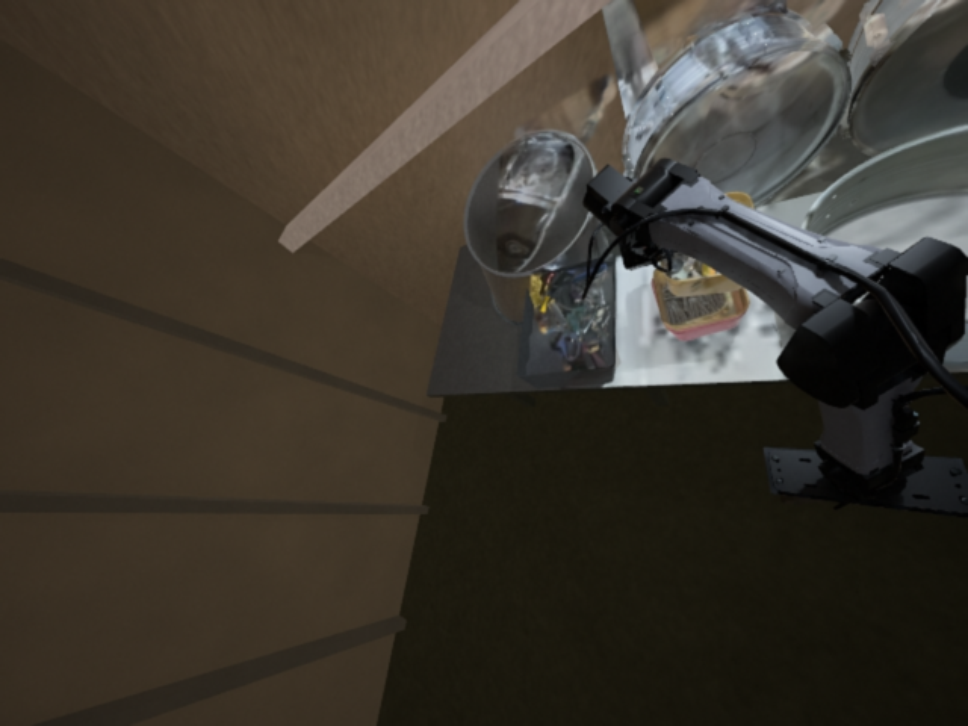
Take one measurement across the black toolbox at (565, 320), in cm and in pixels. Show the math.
Physical size ≈ 26.3 cm
Edge pixels: (523, 320), (615, 322)
Apparent size = √((615 − 523)² + (322 − 320)²) = 92 px
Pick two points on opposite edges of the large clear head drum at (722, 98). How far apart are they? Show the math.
Physical size ≈ 37.0 cm
Edge pixels: (674, 52), (800, 172)
Apparent size = √((800 − 674)² + (172 − 52)²) = 174 px
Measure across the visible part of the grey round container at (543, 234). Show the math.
Physical size ≈ 51.8 cm
Edge pixels: (505, 145), (569, 293)
Apparent size = √((569 − 505)² + (293 − 145)²) = 161 px
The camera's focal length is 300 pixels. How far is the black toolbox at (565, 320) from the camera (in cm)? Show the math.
Distance from the camera = focal length × physical size ÷ apparent size = 300 × 26.3 ÷ 92 = 85.8 cm
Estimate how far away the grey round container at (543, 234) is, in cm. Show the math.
Distance from the camera = focal length × physical size ÷ apparent size = 300 × 51.8 ÷ 161 = 96.5 cm
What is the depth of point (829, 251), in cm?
23.9
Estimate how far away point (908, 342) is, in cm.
17.8
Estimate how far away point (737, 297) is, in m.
0.635
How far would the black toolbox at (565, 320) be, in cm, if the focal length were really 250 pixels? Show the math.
Distance from the camera = focal length × physical size ÷ apparent size = 250 × 26.3 ÷ 92 = 71.5 cm
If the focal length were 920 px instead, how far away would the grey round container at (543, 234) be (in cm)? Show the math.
Distance from the camera = focal length × physical size ÷ apparent size = 920 × 51.8 ÷ 161 = 296.0 cm
